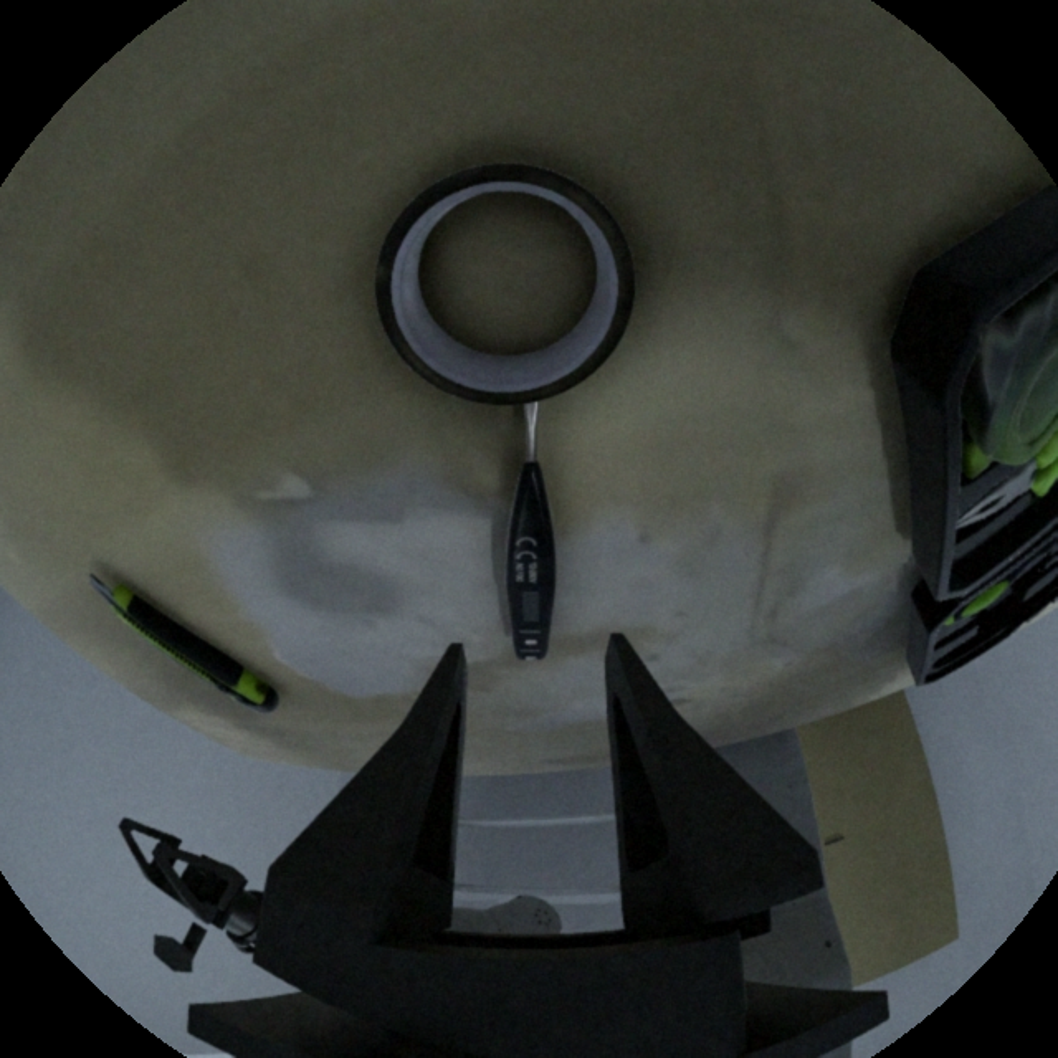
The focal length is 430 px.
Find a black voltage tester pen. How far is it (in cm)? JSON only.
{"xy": [523, 602], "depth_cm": 15.1}
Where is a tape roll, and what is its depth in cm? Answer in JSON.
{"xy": [440, 351], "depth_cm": 8.8}
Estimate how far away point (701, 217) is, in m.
0.073
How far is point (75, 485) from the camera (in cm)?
12.2
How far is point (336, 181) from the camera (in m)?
0.066
